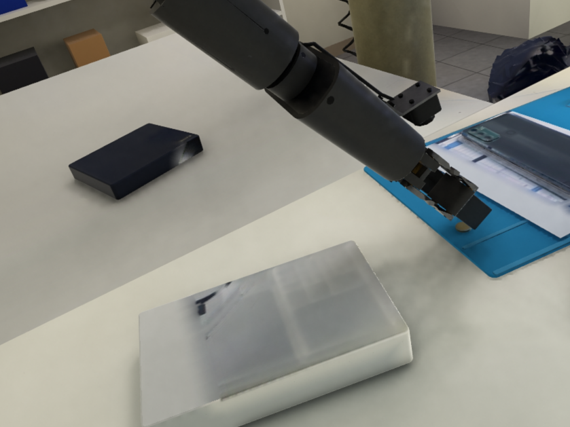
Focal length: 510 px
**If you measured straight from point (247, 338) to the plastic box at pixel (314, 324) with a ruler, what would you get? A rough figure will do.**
The distance is about 0.05 metres.

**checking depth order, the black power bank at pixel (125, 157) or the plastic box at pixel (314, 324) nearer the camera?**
It looks like the plastic box is nearer.

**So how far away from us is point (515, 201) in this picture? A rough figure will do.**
The camera is 0.48 metres from point (515, 201).

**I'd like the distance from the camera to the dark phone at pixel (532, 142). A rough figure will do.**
About 0.55 metres from the camera.

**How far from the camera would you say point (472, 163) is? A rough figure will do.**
Roughly 0.55 metres.

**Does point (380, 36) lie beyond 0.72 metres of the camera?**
Yep

